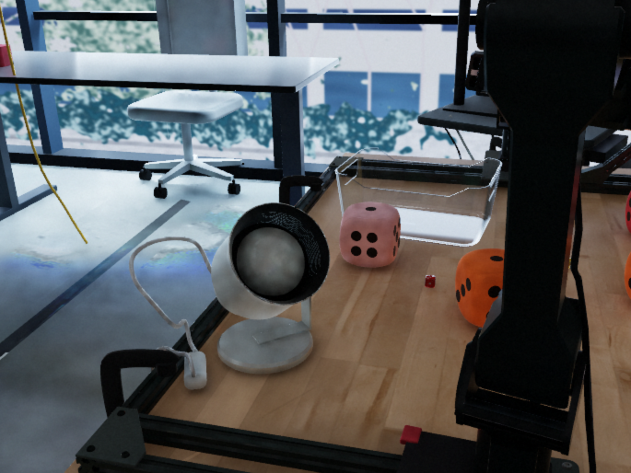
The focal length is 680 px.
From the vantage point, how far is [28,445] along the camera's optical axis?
1.804m

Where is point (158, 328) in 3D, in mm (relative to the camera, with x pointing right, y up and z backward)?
(-539, -316, -2354)

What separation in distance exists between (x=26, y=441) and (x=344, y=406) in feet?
4.645

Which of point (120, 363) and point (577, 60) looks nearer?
point (577, 60)

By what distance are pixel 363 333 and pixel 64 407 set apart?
1401 millimetres

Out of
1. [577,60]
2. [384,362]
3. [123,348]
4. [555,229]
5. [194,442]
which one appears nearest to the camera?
[577,60]

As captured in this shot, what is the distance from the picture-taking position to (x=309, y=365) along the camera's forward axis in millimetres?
782

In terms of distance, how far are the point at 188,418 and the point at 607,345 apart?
0.495m

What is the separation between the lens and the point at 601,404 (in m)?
0.703

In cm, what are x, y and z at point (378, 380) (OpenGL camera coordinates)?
(6.9, -16.0, -75.2)

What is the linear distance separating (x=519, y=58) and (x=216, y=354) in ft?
1.812

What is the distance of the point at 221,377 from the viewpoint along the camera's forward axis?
76.5cm

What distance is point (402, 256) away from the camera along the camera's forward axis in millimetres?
1056

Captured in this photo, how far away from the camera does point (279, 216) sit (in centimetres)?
75.4

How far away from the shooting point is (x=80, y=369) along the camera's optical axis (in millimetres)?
2130

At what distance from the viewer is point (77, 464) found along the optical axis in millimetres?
641

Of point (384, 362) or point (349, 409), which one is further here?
point (384, 362)

